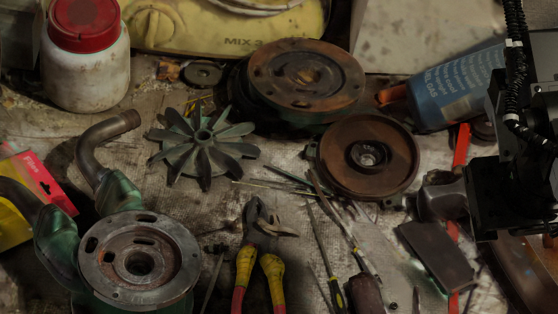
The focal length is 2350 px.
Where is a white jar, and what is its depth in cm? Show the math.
Location: (89, 77)
Edge pixels: (39, 65), (130, 65)
Span in pixels = 130 − 39 = 91 px
Physical span ≈ 9.3 cm
Distance = focal length × physical span / span in pixels = 2350 × 9.3 / 91 = 240.2 cm
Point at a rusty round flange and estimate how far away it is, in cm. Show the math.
Location: (302, 71)
Edge pixels: (248, 80), (365, 80)
Span in pixels = 365 − 248 = 117 px
Physical span ≈ 12.4 cm
Distance = focal length × physical span / span in pixels = 2350 × 12.4 / 117 = 249.1 cm
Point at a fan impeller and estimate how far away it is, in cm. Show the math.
Location: (222, 152)
Edge pixels: (147, 160), (255, 129)
Span in pixels = √((255 − 147)² + (160 − 129)²) = 112 px
Physical span ≈ 11.8 cm
Distance = focal length × physical span / span in pixels = 2350 × 11.8 / 112 = 247.6 cm
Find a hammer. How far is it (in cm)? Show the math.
Location: (543, 304)
Edge pixels: (519, 295), (549, 274)
Span in pixels = √((549 − 519)² + (295 − 274)²) = 37 px
Physical span ≈ 3.7 cm
Distance = focal length × physical span / span in pixels = 2350 × 3.7 / 37 = 235.0 cm
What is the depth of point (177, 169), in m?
2.407
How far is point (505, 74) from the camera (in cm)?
204.0
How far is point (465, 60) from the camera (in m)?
2.447
